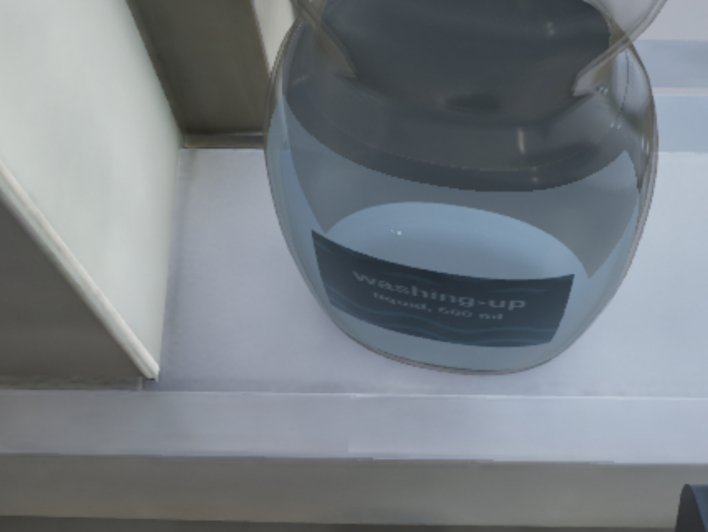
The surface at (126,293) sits 296 millimetres from the camera.
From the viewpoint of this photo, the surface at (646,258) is 335 millimetres away.
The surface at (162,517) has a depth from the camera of 410 millimetres.
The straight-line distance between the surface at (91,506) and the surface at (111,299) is 138 millimetres.
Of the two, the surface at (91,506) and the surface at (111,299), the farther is the surface at (91,506).
